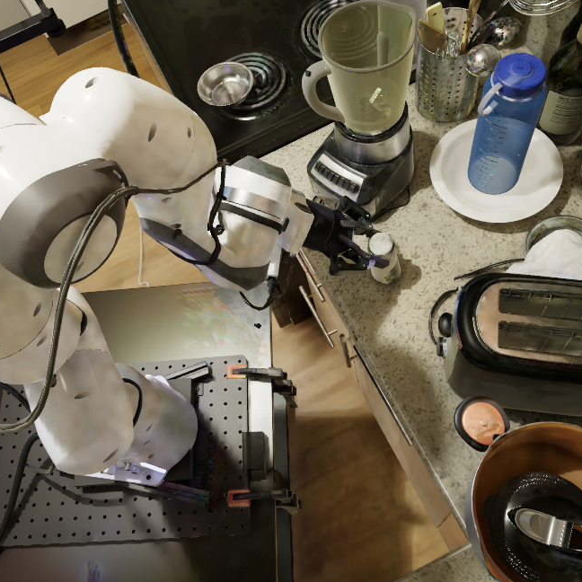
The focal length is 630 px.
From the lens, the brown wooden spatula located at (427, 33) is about 1019 mm away.
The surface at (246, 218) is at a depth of 825 mm.
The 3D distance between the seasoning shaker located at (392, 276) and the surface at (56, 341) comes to 728 mm.
